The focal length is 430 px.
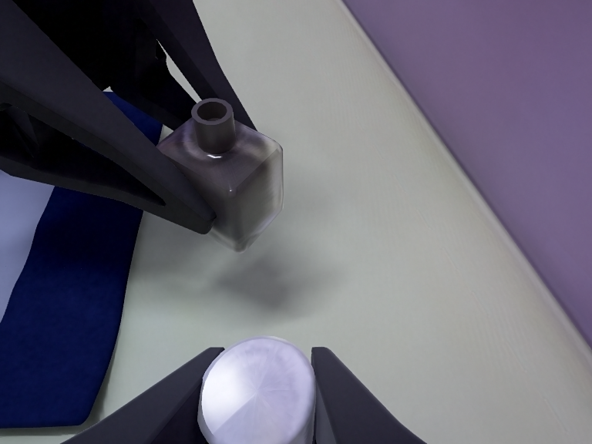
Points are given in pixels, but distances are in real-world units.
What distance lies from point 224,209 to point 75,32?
9.6 cm

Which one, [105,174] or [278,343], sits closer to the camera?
[278,343]

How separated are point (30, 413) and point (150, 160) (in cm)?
10.5

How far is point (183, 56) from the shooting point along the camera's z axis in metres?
0.132

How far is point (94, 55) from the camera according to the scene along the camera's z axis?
0.160m

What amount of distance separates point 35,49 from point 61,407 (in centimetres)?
12.0

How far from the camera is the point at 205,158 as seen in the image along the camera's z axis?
0.410 ft

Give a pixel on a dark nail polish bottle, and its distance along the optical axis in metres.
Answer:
(219, 157), 0.125 metres

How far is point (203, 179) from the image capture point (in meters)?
0.122

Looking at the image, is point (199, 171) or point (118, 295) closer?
point (199, 171)

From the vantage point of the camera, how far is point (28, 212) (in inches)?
8.36

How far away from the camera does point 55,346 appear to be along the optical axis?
0.567ft

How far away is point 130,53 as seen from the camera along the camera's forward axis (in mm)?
150

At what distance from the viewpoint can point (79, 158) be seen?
14.6 centimetres

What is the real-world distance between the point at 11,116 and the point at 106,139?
4.2 centimetres

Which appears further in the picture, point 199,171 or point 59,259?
point 59,259

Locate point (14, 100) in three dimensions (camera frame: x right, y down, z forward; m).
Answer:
(-0.070, -0.030, 0.108)

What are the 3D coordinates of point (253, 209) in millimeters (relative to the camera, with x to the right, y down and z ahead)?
(-13, -4, 133)
